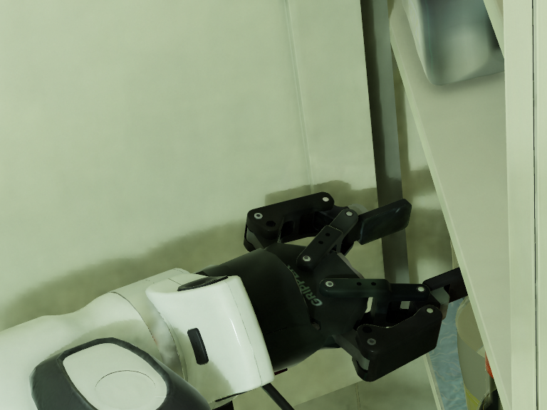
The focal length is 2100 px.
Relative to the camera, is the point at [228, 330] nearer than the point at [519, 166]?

nope

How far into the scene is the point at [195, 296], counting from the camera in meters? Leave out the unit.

1.18

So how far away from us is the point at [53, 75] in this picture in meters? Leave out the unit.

1.23

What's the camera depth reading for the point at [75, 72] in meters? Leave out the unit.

1.23

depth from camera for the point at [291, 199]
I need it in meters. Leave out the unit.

1.33

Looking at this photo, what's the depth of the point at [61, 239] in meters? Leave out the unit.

1.33

